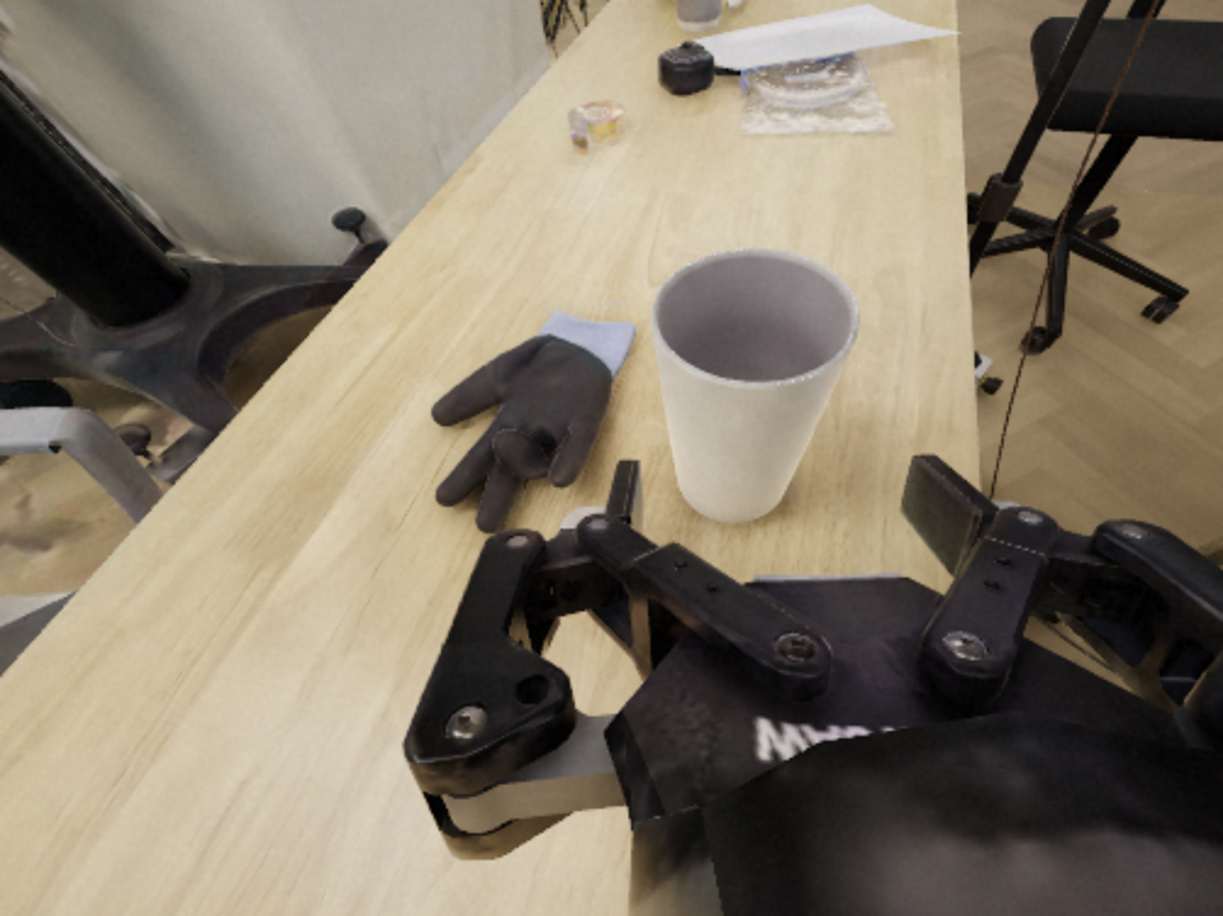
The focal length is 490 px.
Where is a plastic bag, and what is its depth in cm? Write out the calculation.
Location: (844, 81)
Endpoints: (740, 94), (876, 91)
Apparent span = √((876 − 740)² + (94 − 91)²) = 136 px
Real span ≈ 15.3 cm
Depth = focal length × real span / apparent span = 490 × 15.3 / 136 = 55.1 cm
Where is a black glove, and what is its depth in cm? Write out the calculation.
Location: (537, 429)
Endpoints: (436, 492), (630, 347)
Apparent span = √((630 − 436)² + (492 − 347)²) = 242 px
Real span ≈ 17.1 cm
Depth = focal length × real span / apparent span = 490 × 17.1 / 242 = 34.6 cm
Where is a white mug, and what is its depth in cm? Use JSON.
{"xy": [732, 376], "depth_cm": 28.0}
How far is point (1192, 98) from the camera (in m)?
0.892
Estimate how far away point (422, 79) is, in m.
1.264
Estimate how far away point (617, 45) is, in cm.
68.3
